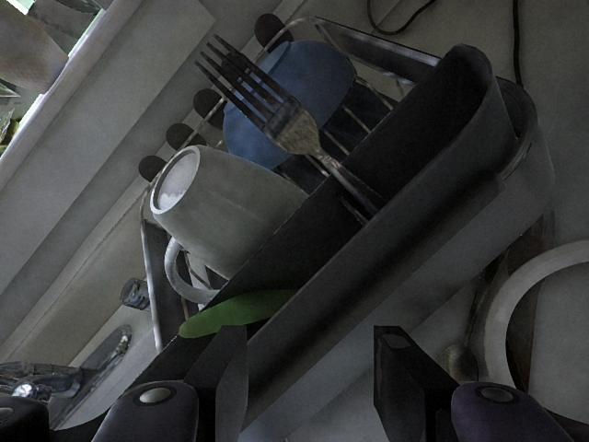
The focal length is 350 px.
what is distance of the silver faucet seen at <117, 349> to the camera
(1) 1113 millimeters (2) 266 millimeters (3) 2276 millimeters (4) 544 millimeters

4

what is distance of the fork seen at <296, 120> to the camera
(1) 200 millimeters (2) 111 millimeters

1

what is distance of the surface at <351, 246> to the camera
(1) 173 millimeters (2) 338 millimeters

1

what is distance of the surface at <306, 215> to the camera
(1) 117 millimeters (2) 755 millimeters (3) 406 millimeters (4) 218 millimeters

4

